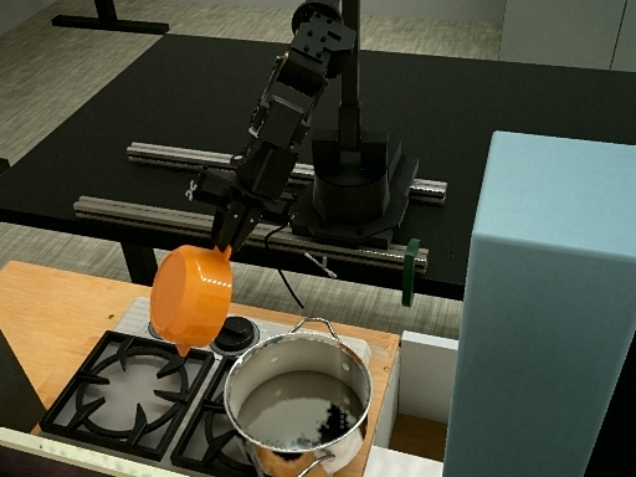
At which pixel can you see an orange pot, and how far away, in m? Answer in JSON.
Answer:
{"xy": [196, 302], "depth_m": 0.584}

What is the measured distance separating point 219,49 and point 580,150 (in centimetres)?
133.0

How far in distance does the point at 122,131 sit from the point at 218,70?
286 mm

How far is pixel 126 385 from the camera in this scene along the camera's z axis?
0.755 m

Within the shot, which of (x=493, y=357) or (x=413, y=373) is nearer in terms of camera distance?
(x=493, y=357)

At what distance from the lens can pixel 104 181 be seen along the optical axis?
1.139 m

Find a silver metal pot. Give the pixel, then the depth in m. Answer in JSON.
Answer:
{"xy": [303, 426], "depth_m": 0.674}

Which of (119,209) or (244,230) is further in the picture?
(119,209)

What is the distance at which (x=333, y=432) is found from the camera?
0.667m

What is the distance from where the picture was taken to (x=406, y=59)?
145.6 cm

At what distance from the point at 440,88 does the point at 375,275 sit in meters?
0.554

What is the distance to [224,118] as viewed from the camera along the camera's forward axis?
4.229 feet

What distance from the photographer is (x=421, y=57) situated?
1.457 metres

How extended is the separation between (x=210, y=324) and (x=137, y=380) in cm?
21.2

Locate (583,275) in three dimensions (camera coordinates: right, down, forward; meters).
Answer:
(0.103, 0.014, 0.267)

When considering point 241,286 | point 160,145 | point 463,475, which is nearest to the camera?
point 463,475

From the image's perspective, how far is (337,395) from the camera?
0.701 m

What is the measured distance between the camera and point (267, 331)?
81.0 centimetres

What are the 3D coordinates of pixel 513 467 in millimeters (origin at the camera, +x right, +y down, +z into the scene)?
(101, 119, 355)
